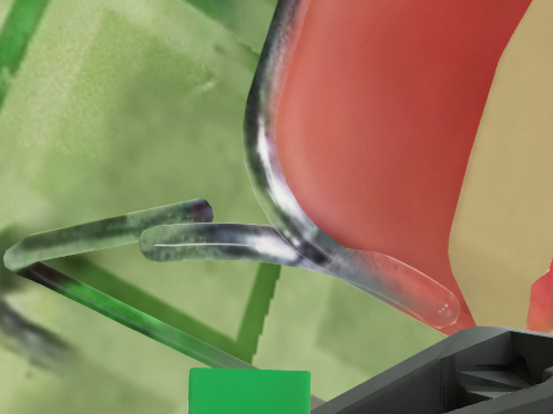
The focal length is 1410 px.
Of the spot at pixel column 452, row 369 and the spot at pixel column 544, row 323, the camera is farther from the spot at pixel column 544, row 323.
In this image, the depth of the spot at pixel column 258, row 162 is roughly 771 millimeters.
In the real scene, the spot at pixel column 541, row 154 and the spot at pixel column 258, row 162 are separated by 150 millimeters, point to point.
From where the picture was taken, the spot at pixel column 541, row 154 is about 742 millimeters away.
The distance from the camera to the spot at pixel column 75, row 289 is 1158 millimeters.
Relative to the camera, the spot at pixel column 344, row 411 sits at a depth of 236 millimeters.
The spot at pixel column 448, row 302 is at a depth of 765 millimeters.
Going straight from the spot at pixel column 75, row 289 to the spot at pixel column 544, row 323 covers 677 millimeters.
